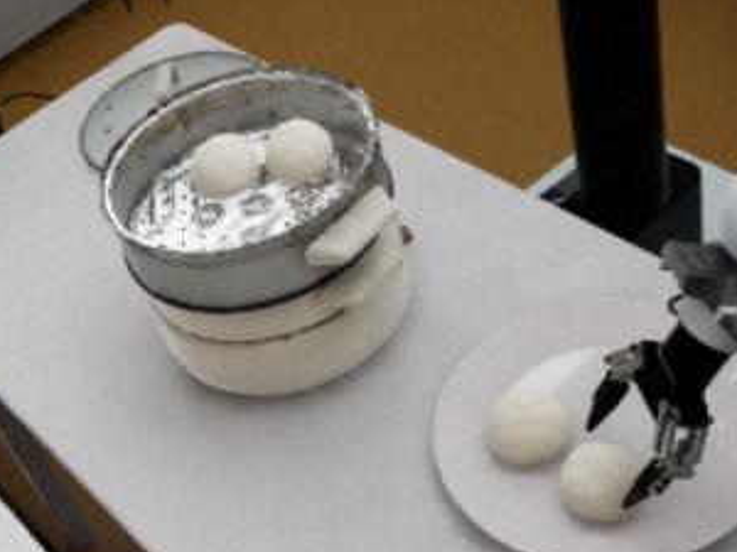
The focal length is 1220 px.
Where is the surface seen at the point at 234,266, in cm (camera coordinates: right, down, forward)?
(-12.6, -0.9, 114.9)

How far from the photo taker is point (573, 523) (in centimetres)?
111.0

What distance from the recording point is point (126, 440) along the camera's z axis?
129.4 centimetres

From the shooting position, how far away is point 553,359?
1249 mm

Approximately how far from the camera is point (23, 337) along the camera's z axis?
1442 mm

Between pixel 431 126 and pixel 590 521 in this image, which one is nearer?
pixel 590 521

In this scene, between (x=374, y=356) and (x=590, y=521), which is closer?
(x=590, y=521)

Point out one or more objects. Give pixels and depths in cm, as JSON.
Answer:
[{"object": "white steamed baozi", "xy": [600, 486], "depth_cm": 108.7}, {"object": "steamer", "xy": [330, 229], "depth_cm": 116.1}, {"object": "cream electric pot", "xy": [202, 339], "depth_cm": 125.4}]

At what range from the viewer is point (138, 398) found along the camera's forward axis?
52.49 inches

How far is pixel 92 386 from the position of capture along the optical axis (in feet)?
4.465

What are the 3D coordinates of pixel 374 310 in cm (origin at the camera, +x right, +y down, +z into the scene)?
(0.6, 3.5, 126.9)

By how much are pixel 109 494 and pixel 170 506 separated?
73mm

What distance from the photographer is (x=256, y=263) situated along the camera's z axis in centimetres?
115.0

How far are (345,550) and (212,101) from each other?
1.708ft

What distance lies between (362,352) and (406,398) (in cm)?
6.9

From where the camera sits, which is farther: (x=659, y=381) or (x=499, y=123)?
(x=499, y=123)

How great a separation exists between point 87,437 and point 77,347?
143 millimetres

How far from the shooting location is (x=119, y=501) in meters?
1.237
